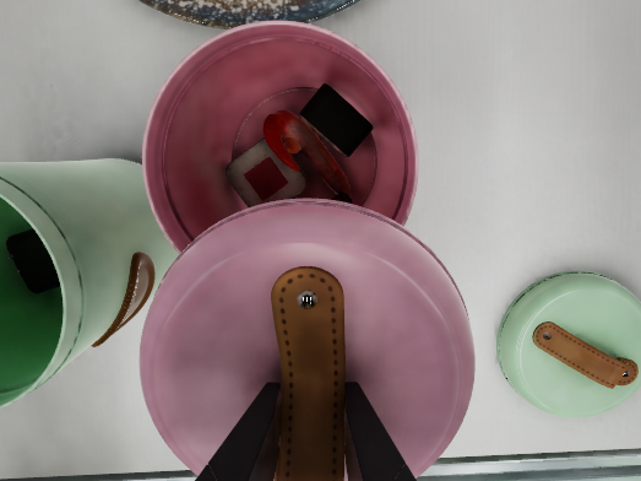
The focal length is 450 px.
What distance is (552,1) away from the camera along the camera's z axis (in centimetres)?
30.0

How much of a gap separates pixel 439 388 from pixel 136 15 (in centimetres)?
30.6

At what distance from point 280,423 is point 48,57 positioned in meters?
0.310

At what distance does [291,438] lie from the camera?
13.4 centimetres

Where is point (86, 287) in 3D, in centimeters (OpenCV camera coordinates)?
(-9.9, 2.0, 19.4)

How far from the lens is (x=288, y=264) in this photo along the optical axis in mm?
127

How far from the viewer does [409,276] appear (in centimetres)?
12.8

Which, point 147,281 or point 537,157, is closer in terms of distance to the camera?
point 147,281

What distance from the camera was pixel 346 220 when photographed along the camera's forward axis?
130mm

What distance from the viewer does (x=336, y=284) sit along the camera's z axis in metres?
0.127

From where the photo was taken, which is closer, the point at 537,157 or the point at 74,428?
the point at 537,157

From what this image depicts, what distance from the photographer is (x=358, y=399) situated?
0.126 metres

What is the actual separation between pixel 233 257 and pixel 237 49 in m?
0.095

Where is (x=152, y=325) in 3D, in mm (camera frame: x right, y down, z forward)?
(-50, 25, 135)

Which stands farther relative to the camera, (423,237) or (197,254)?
(423,237)

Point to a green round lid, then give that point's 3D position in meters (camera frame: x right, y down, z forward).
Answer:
[571,334], at (0.177, 0.066, 0.315)

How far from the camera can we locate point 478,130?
1.038 ft

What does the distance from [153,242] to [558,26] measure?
11.78 inches
